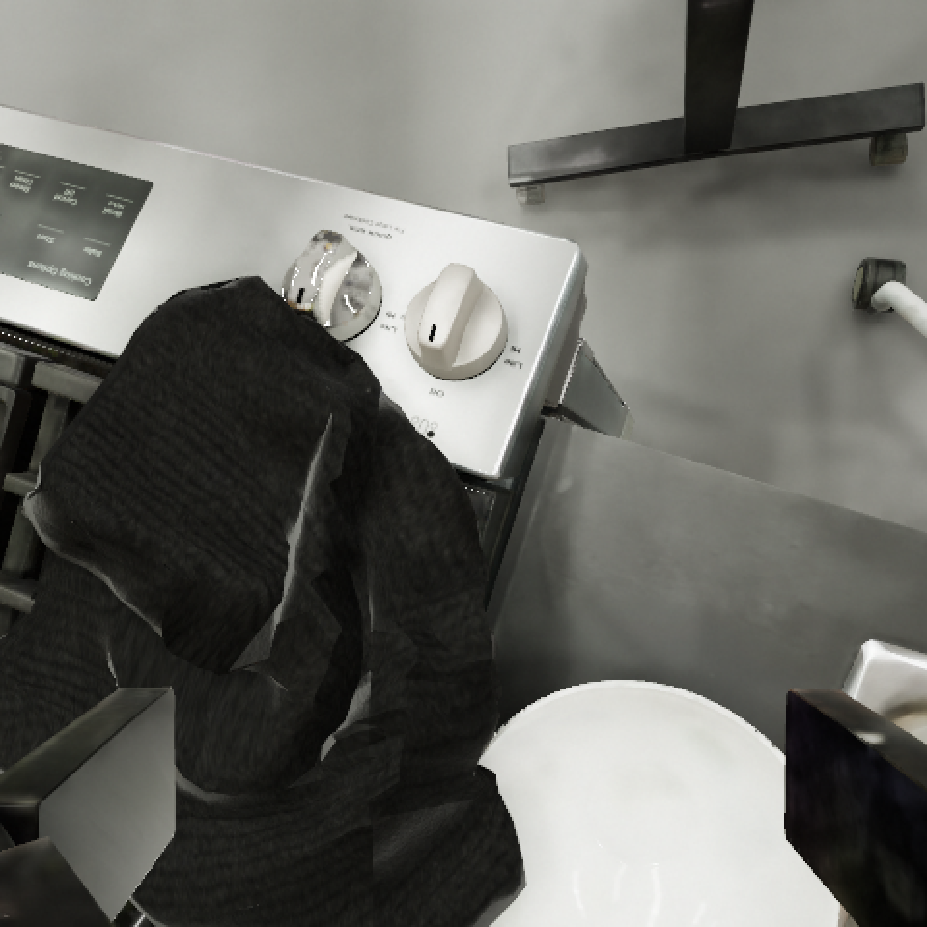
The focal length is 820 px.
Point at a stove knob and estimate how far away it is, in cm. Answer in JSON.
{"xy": [346, 308], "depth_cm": 41.2}
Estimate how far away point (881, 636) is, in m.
0.422
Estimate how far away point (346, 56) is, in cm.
143.2
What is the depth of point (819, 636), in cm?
43.0
